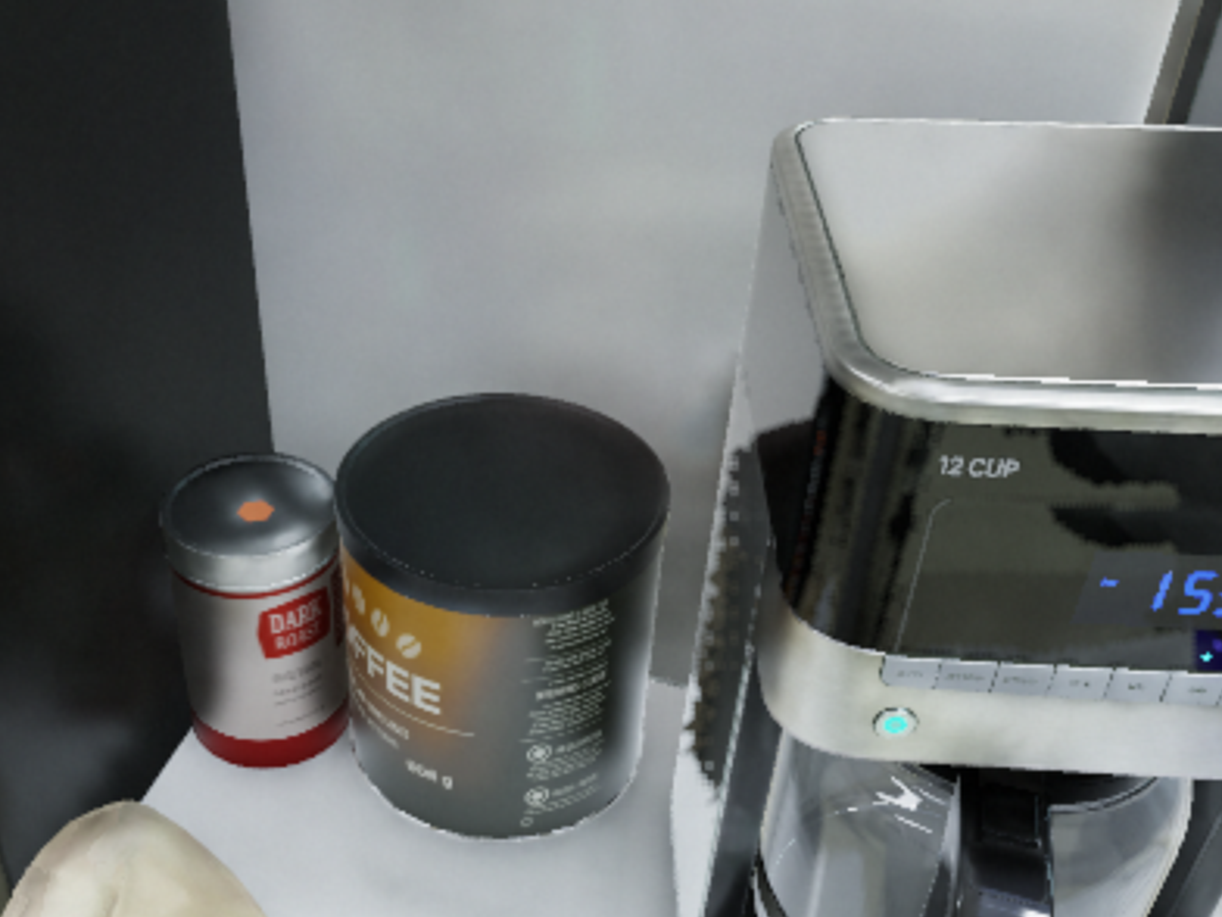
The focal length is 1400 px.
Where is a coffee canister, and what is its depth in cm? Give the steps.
Location: (437, 722)
Edges: (349, 691), (644, 696)
Apparent span = √((644 - 349)² + (696 - 691)²) = 295 px
Real span ≈ 14.7 cm
Distance = focal length · real span / apparent span = 1400 · 14.7 / 295 = 69.8 cm
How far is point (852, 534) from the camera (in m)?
0.39
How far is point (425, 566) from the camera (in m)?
0.62
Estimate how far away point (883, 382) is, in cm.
36.7
